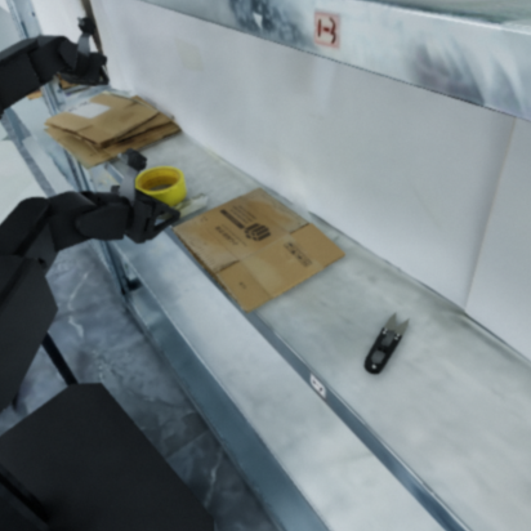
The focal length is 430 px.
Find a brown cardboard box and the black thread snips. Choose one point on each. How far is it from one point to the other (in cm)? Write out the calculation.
Brown cardboard box: at (270, 257), depth: about 65.9 cm
Black thread snips: at (391, 326), depth: about 55.0 cm
Gap in the image plane: about 16.7 cm
Depth gap = 65.9 - 55.0 = 10.9 cm
Total distance = sqrt(gap in the image plane^2 + depth gap^2) = sqrt(16.7^2 + 10.9^2) = 19.9 cm
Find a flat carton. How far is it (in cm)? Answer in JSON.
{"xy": [117, 110], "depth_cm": 106.5}
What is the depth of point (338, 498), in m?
0.774
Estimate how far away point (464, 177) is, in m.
0.446
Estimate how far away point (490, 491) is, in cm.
40.7
